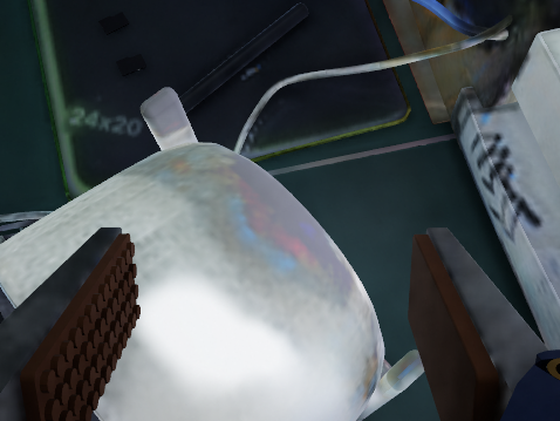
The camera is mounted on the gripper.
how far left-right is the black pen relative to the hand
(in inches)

2.2in left

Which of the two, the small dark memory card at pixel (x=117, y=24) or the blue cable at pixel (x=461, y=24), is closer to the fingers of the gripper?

the blue cable

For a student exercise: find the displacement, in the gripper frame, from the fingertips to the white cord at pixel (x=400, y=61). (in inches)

2.1in right, 0.9in up, 7.4in forward

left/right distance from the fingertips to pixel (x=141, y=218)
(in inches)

1.3in left

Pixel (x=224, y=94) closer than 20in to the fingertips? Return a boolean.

true

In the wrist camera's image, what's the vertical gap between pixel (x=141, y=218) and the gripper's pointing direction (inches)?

0.2in up

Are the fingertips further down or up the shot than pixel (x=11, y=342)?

up

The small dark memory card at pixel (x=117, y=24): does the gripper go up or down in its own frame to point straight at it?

up

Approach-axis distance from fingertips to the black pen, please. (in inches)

9.0in

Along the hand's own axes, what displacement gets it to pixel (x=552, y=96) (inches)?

4.5in right, 0.5in up, 6.0in forward

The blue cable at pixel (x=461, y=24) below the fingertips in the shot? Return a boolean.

false

